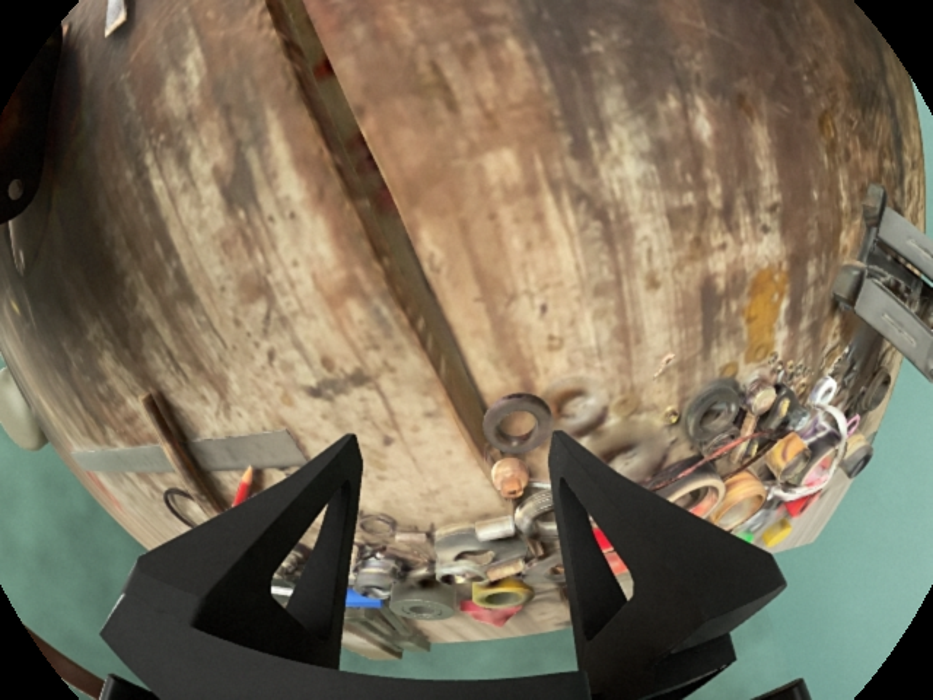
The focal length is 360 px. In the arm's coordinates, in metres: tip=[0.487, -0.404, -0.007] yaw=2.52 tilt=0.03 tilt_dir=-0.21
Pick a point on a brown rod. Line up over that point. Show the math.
Brown rod: pixel (178, 458)
Where the gripper would land: (459, 350)
Gap right in the picture ≈ -0.173 m
Gap up in the picture ≈ -0.055 m
Picture right, in the arm's axes = (cos(yaw), sin(yaw)) = (cos(2.52), sin(2.52)) = (-0.813, 0.582)
Picture up, in the arm's axes = (-sin(yaw), cos(yaw)) = (-0.582, -0.813)
Move = gap right × picture right + gap up × picture up = -0.173 × (-0.813, 0.582) + (-0.055) × (-0.582, -0.813) = (0.173, -0.056) m
New position = tip + move = (0.487, -0.404) + (0.173, -0.056) = (0.660, -0.460) m
Length of the move = √(0.173² + (-0.056)²) = 0.182 m
Lined up already (within 0.02 m)? 0.182 ≥ 0.02, so no
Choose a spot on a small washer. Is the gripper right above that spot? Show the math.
Small washer: pixel (531, 401)
Where the gripper would land: (459, 350)
Gap right in the picture ≈ 0.029 m
Gap up in the picture ≈ -0.006 m
Picture right, in the arm's axes = (cos(yaw), sin(yaw)) = (cos(2.52), sin(2.52)) = (-0.813, 0.582)
Picture up, in the arm's axes = (-sin(yaw), cos(yaw)) = (-0.582, -0.813)
Move = gap right × picture right + gap up × picture up = 0.029 × (-0.813, 0.582) + (-0.006) × (-0.582, -0.813) = (-0.020, 0.022) m
New position = tip + move = (0.487, -0.404) + (-0.020, 0.022) = (0.467, -0.382) m
Length of the move = √((-0.020)² + 0.022²) = 0.030 m
Lined up (within 0.02 m)? 0.030 ≥ 0.02, so no
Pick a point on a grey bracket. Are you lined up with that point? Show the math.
Grey bracket: pixel (853, 288)
Where the gripper would land: (459, 350)
Gap right in the picture ≈ 0.200 m
Gap up in the picture ≈ 0.056 m
Picture right, in the arm's axes = (cos(yaw), sin(yaw)) = (cos(2.52), sin(2.52)) = (-0.813, 0.582)
Picture up, in the arm's axes = (-sin(yaw), cos(yaw)) = (-0.582, -0.813)
Move = gap right × picture right + gap up × picture up = 0.200 × (-0.813, 0.582) + 0.056 × (-0.582, -0.813) = (-0.195, 0.071) m
New position = tip + move = (0.487, -0.404) + (-0.195, 0.071) = (0.292, -0.333) m
Length of the move = √((-0.195)² + 0.071²) = 0.208 m
Lined up (within 0.02 m)? 0.208 ≥ 0.02, so no
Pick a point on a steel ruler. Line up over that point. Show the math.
Steel ruler: pixel (225, 455)
Where the gripper would land: (459, 350)
Gap right in the picture ≈ -0.137 m
Gap up in the picture ≈ -0.054 m
Picture right, in the arm's axes = (cos(yaw), sin(yaw)) = (cos(2.52), sin(2.52)) = (-0.813, 0.582)
Picture up, in the arm's axes = (-sin(yaw), cos(yaw)) = (-0.582, -0.813)
Move = gap right × picture right + gap up × picture up = -0.137 × (-0.813, 0.582) + (-0.054) × (-0.582, -0.813) = (0.143, -0.036) m
New position = tip + move = (0.487, -0.404) + (0.143, -0.036) = (0.630, -0.440) m
Length of the move = √(0.143² + (-0.036)²) = 0.147 m
Lined up already (within 0.02 m)? 0.147 ≥ 0.02, so no
